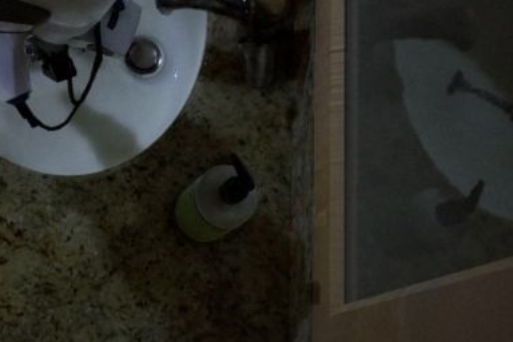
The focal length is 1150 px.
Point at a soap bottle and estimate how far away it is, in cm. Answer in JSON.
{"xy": [198, 203], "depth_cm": 122.3}
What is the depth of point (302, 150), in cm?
133.4
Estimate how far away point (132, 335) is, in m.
1.282
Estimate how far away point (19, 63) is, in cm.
124.3
